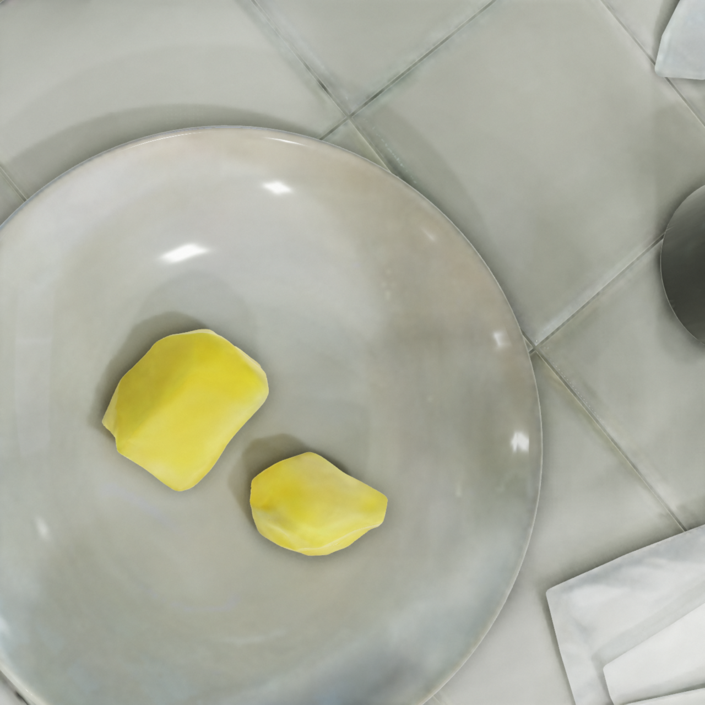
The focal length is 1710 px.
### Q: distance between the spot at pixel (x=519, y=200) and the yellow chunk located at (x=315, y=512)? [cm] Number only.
15.1

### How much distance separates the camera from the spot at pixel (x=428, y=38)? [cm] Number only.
64.7

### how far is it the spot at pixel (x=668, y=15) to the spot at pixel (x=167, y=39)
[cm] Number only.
19.6

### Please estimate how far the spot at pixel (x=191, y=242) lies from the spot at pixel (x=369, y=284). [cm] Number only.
6.6

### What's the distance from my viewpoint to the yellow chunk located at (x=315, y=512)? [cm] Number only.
57.7

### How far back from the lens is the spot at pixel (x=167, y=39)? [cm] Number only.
62.8

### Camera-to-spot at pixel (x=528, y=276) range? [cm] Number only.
64.4

